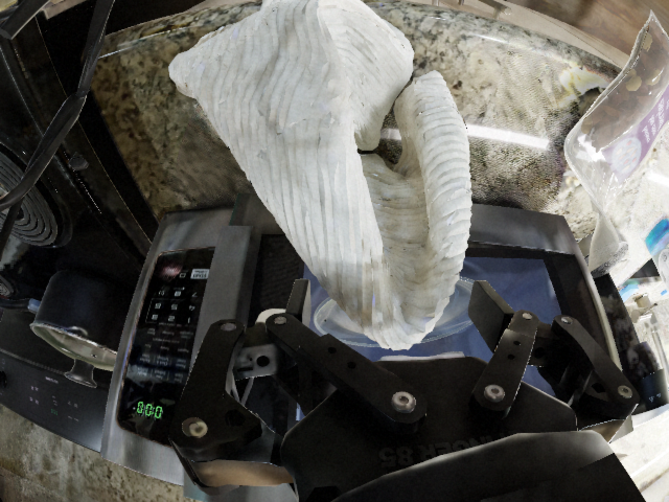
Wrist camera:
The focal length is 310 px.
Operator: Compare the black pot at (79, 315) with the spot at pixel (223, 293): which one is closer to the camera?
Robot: spot at pixel (223, 293)
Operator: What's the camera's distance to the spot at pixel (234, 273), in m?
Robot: 0.199
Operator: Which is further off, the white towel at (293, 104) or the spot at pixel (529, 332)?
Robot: white towel at (293, 104)
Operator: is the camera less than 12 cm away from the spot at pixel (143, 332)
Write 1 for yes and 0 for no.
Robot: 0
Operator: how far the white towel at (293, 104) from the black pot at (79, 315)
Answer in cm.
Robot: 38.3
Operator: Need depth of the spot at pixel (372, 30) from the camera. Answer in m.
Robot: 0.167
